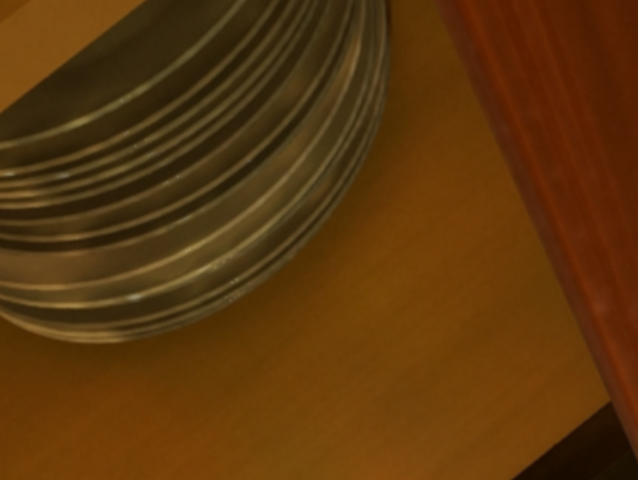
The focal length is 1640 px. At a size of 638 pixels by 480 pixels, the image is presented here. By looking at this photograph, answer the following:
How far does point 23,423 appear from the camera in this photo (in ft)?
1.97

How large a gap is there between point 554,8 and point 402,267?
1.011 ft

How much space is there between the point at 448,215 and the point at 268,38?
4.61 inches

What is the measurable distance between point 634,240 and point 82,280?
0.822ft

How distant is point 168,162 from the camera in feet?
1.68

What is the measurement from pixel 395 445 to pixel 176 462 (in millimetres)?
80

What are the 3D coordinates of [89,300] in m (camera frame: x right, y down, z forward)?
(-0.077, 0.020, 0.555)

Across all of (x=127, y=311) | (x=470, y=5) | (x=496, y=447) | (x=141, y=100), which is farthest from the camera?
(x=127, y=311)

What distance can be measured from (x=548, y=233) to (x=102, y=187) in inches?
8.07

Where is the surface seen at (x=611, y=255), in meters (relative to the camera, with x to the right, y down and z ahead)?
(0.062, 0.003, 0.347)

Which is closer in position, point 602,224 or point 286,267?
point 602,224

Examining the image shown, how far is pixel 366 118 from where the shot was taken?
1.891ft

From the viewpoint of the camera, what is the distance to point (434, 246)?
58.1 centimetres

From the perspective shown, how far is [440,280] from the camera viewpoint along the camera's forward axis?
1.881ft

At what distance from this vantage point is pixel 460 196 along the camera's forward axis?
58.8cm

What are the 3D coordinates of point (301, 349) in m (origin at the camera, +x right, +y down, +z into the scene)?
(-0.006, 0.038, 0.578)

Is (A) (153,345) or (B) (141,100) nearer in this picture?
(B) (141,100)

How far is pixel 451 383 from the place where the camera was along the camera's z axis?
1.811 ft

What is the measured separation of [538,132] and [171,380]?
30.5cm

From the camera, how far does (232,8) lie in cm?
48.2

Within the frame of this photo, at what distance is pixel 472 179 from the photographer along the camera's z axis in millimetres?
590

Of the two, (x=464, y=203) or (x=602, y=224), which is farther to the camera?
(x=464, y=203)

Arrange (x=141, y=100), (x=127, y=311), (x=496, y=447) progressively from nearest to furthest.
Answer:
(x=141, y=100), (x=496, y=447), (x=127, y=311)
